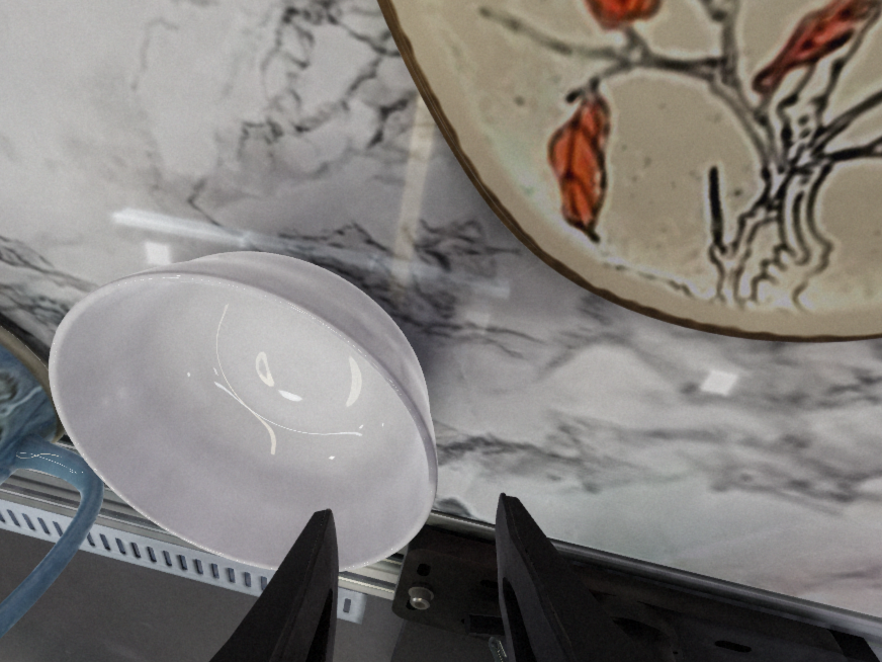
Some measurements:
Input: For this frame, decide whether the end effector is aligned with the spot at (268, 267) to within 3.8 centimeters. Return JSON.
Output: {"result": false}
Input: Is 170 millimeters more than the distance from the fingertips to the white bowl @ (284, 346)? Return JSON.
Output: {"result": true}
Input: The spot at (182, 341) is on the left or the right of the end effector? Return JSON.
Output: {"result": "left"}
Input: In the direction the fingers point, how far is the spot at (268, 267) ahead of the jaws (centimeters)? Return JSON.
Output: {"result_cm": 3.5}
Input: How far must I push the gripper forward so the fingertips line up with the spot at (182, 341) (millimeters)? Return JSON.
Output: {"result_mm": 66}
